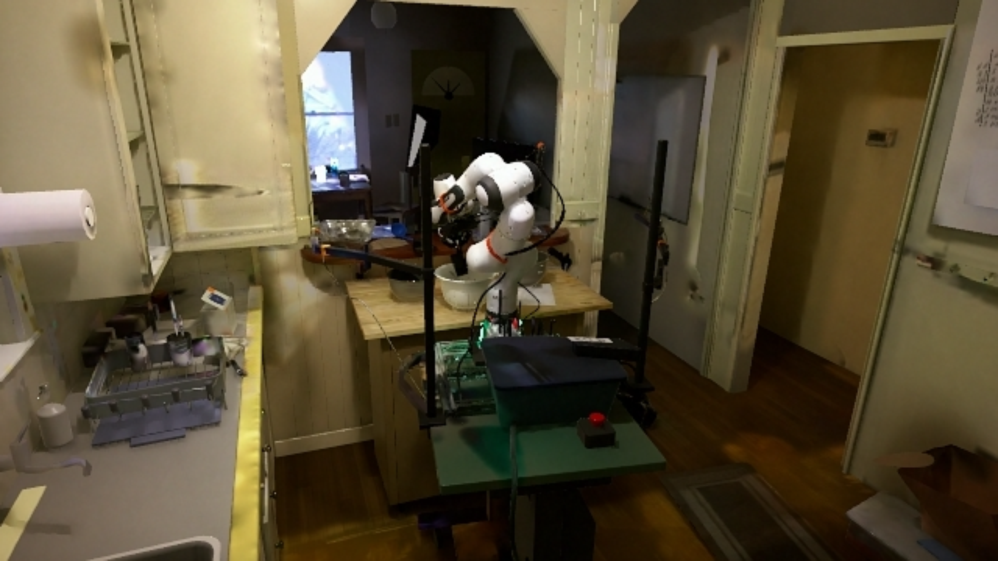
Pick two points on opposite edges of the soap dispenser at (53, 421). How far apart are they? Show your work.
True size ≈ 11.8 cm
Edges: (49, 403), (60, 447)
Size in pixels = sqrt((60 - 49)^2 + (447 - 403)^2) = 45 px
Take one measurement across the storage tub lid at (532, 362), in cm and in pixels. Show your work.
True size ≈ 37.3 cm
Edges: (486, 364), (606, 359)
Size in pixels = sqrt((606 - 486)^2 + (364 - 359)^2) = 120 px
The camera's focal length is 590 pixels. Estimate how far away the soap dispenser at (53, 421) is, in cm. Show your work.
Distance = focal length * true size / size in pixels = 590 * 11.8 / 45 = 154.7 cm
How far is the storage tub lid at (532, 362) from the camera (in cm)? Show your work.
Distance = focal length * true size / size in pixels = 590 * 37.3 / 120 = 183.4 cm
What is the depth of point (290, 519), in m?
2.591
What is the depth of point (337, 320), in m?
2.905
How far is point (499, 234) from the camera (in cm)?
192.4
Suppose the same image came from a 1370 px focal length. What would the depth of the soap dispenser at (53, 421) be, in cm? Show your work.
Distance = focal length * true size / size in pixels = 1370 * 11.8 / 45 = 359.2 cm
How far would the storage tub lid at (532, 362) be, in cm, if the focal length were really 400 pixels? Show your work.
Distance = focal length * true size / size in pixels = 400 * 37.3 / 120 = 124.3 cm
